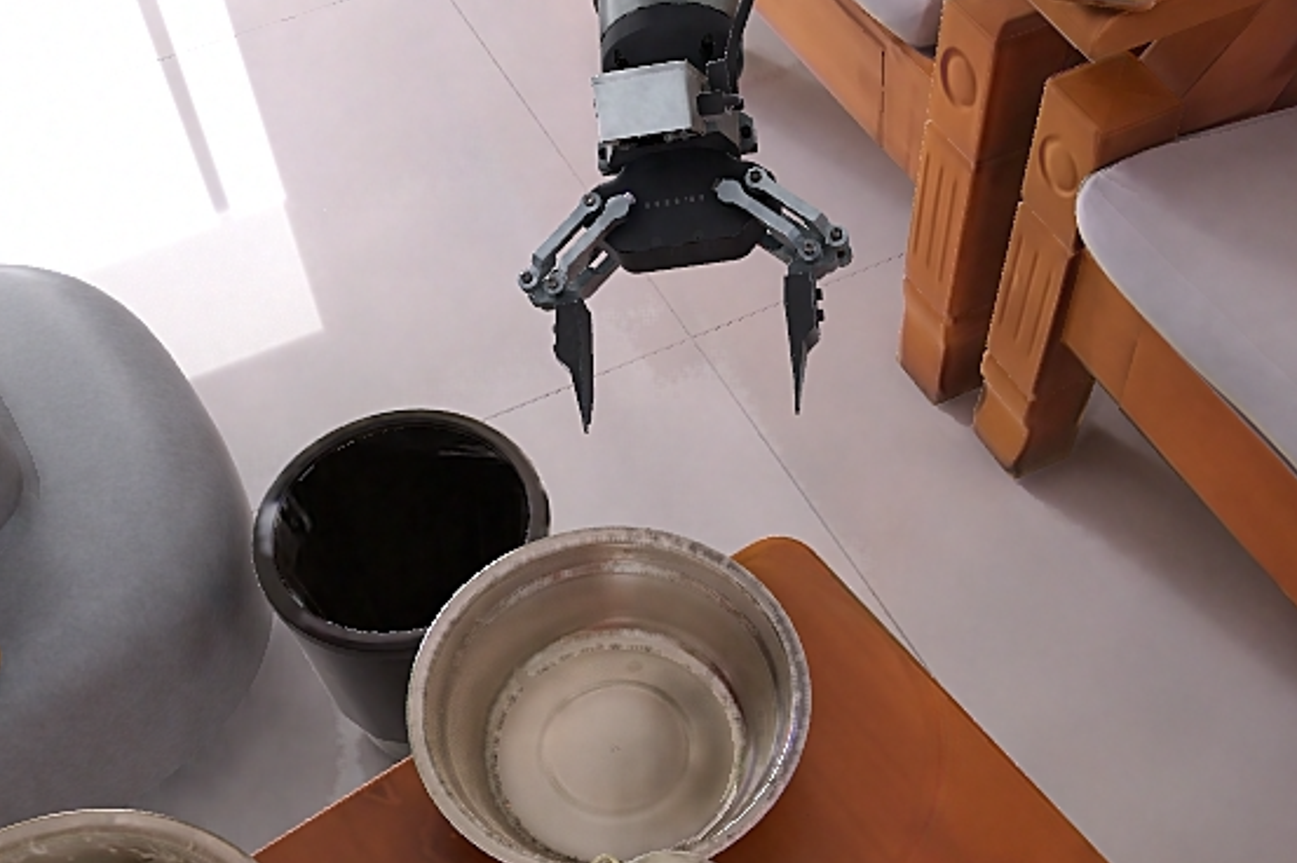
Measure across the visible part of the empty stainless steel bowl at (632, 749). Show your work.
Real size ≈ 21.8 cm
Edges: (410, 744), (804, 657)
Size in the image = √((804 − 410)² + (744 − 657)²) = 403 px
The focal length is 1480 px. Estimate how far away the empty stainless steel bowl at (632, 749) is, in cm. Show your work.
Distance from the camera = focal length × real size / size in the image = 1480 × 21.8 / 403 = 80.1 cm
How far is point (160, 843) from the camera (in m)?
0.76
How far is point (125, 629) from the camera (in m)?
1.16
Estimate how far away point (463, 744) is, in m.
0.84
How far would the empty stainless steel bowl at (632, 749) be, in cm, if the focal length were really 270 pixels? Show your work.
Distance from the camera = focal length × real size / size in the image = 270 × 21.8 / 403 = 14.6 cm
